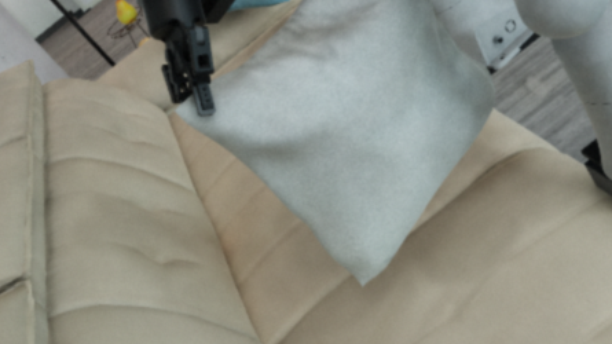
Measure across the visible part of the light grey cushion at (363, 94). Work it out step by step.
Physical size ~ 34.5 cm
Opposite edges: (275, 194), (437, 13)
Size in the image = sqrt((437 - 275)**2 + (194 - 13)**2) = 243 px
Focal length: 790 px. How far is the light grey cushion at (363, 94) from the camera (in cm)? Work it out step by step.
Depth = focal length * physical size / size in the image = 790 * 34.5 / 243 = 112.2 cm
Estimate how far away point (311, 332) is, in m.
1.30
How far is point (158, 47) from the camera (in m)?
2.41
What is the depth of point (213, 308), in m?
1.36
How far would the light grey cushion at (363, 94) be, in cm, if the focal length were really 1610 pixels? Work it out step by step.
Depth = focal length * physical size / size in the image = 1610 * 34.5 / 243 = 228.6 cm
